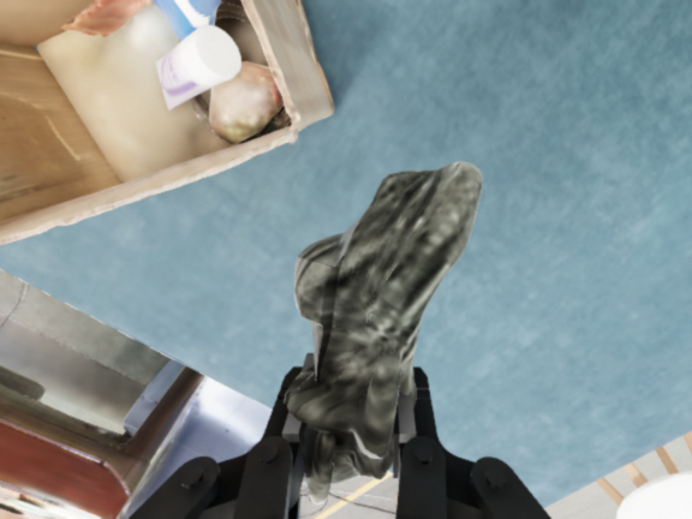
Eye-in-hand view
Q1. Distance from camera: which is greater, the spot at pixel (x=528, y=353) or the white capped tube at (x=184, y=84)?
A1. spot at pixel (x=528, y=353)

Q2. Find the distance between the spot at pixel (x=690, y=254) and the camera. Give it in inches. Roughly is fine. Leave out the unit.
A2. 13

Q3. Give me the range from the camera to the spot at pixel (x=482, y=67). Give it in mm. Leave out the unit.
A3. 275

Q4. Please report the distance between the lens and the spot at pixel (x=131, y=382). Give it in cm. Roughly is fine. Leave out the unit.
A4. 163

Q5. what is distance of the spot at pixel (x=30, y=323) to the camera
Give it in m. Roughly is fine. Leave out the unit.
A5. 1.52

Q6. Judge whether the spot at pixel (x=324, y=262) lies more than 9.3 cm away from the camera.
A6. yes

